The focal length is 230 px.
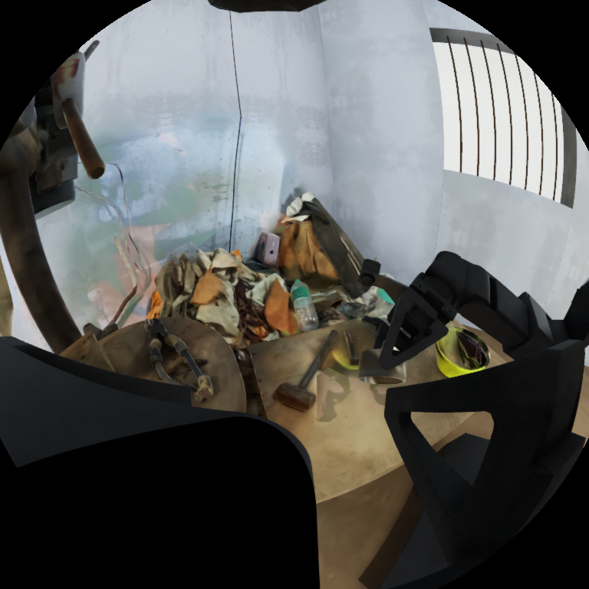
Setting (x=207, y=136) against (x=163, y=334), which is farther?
(x=207, y=136)

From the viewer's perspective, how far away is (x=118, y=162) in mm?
550

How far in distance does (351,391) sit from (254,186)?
0.987 m

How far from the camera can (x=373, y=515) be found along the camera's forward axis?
47.0 cm

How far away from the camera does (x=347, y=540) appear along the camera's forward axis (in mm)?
404

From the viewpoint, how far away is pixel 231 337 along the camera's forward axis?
0.718 metres

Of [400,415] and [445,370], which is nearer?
[400,415]

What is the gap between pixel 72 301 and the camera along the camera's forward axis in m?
0.576

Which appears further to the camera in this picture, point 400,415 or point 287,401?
point 287,401

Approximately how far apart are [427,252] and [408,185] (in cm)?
43.8

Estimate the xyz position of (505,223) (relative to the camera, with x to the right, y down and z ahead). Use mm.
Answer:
(1216, -408, 845)

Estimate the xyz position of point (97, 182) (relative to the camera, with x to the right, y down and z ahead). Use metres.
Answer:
(-0.712, -0.406, 0.521)

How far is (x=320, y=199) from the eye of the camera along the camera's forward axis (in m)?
1.384

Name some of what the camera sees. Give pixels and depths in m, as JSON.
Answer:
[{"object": "pliers", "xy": [182, 348], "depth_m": 0.292}, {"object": "grey ring", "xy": [373, 375], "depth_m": 0.208}, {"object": "feed lever", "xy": [88, 156], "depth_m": 0.083}, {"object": "pinkish box", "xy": [269, 257], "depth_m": 1.043}, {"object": "hammer", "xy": [286, 395], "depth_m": 0.496}, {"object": "brown sack", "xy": [309, 264], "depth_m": 1.001}]

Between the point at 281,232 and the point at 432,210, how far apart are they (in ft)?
3.037

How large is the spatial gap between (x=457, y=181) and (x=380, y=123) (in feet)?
1.898

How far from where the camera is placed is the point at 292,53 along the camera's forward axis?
78.0 cm

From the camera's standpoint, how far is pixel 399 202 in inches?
47.98
